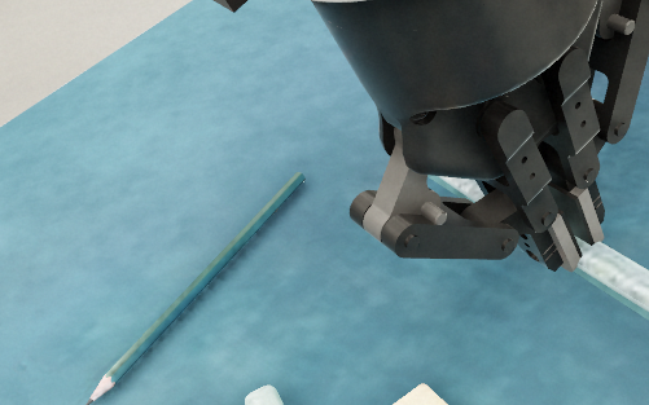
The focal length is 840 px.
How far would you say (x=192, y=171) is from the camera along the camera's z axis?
1.668ft

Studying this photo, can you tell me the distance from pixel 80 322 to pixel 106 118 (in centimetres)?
19.2

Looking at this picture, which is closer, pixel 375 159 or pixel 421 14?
pixel 421 14

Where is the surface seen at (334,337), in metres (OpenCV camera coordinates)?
(0.005, 0.062, 0.387)

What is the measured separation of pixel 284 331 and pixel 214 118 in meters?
0.20

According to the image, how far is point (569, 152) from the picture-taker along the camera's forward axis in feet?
0.93

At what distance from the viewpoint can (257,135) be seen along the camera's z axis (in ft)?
1.72

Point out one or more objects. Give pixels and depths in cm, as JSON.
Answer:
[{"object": "green pencil", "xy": [113, 372], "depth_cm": 38.8}]

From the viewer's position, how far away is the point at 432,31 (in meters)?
0.20

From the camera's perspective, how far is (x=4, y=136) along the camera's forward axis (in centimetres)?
58.4

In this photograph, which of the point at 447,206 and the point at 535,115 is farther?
the point at 447,206

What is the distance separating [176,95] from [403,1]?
40.3 cm

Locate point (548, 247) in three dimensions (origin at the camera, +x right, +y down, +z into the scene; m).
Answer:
(0.084, 0.017, 0.315)

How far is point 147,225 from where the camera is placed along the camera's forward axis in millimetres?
477

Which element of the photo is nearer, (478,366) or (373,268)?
(478,366)

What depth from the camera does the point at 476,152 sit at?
0.26 metres

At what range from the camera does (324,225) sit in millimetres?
447

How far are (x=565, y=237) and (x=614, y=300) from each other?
3.09 inches
